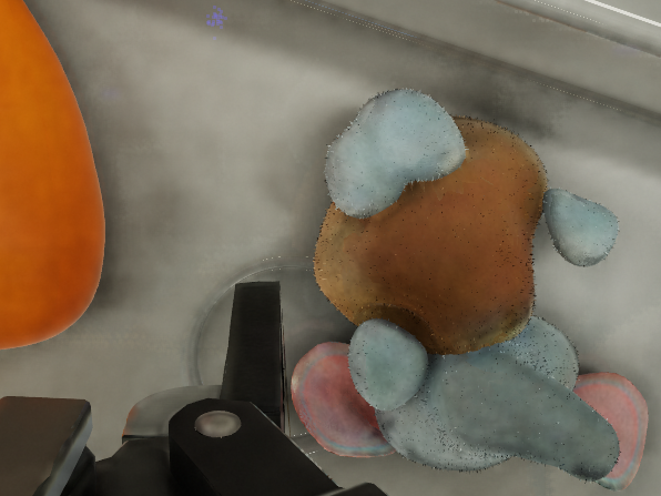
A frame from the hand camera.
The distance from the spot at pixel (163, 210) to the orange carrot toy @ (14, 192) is 4.0 centimeters.
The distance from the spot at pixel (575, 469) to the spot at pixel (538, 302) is 5.2 centimeters.
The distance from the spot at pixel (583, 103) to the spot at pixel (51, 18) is 10.7 centimeters.
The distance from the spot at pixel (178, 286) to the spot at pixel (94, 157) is 3.1 centimeters.
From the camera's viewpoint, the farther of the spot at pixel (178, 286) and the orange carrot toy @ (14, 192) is the spot at pixel (178, 286).
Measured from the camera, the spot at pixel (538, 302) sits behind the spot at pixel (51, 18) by 3.4 centimeters.
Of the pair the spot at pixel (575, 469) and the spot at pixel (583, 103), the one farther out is the spot at pixel (583, 103).
